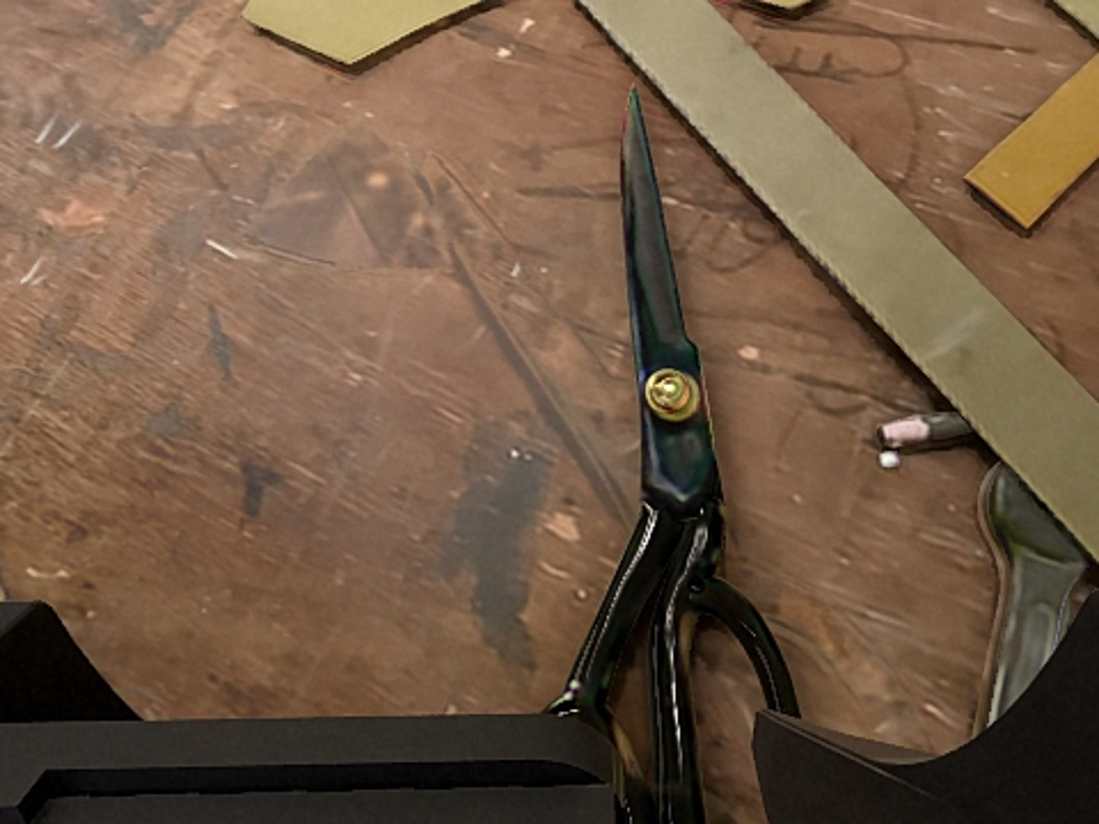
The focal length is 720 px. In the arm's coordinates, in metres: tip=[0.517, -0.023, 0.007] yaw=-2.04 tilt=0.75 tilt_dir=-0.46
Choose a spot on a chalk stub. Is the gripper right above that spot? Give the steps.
Chalk stub: at (923, 433)
Going straight down, the gripper lands at: (601, 710)
Offset right in the image ≈ 0.101 m
Offset up in the image ≈ 0.079 m
Image right, in the arm's axes = (cos(yaw), sin(yaw)) = (cos(-2.04), sin(-2.04)) = (-0.452, -0.892)
Image up, in the arm's axes = (-sin(yaw), cos(yaw)) = (0.892, -0.452)
Move = offset right × image right + offset up × image up = 0.101 × (-0.452, -0.892) + 0.079 × (0.892, -0.452) = (0.025, -0.126) m
Target = tip + move = (0.517, -0.023) + (0.025, -0.126) = (0.542, -0.149) m
Length of the move = √(0.025² + (-0.126)²) = 0.128 m
Lined up (within 0.02 m)? 0.128 ≥ 0.02, so no
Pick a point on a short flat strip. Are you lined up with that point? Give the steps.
Short flat strip: at (1065, 477)
Going straight down, the gripper lands at: (601, 710)
Offset right in the image ≈ 0.142 m
Offset up in the image ≈ 0.064 m
Image right, in the arm's axes = (cos(yaw), sin(yaw)) = (cos(-2.04), sin(-2.04)) = (-0.452, -0.892)
Image up, in the arm's axes = (-sin(yaw), cos(yaw)) = (0.892, -0.452)
Move = offset right × image right + offset up × image up = 0.142 × (-0.452, -0.892) + 0.064 × (0.892, -0.452) = (-0.007, -0.156) m
Target = tip + move = (0.517, -0.023) + (-0.007, -0.156) = (0.510, -0.179) m
Length of the move = √((-0.007)² + (-0.156)²) = 0.156 m
Lined up (within 0.02 m)? 0.156 ≥ 0.02, so no
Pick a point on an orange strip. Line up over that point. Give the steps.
Orange strip: at (1042, 165)
Going straight down, the gripper lands at: (601, 710)
Offset right in the image ≈ 0.159 m
Offset up in the image ≈ 0.182 m
Image right, in the arm's axes = (cos(yaw), sin(yaw)) = (cos(-2.04), sin(-2.04)) = (-0.452, -0.892)
Image up, in the arm's axes = (-sin(yaw), cos(yaw)) = (0.892, -0.452)
Move = offset right × image right + offset up × image up = 0.159 × (-0.452, -0.892) + 0.182 × (0.892, -0.452) = (0.090, -0.224) m
Target = tip + move = (0.517, -0.023) + (0.090, -0.224) = (0.607, -0.247) m
Length of the move = √(0.090² + (-0.224)²) = 0.241 m
Lined up to begin with (within 0.02 m)? 0.241 ≥ 0.02, so no
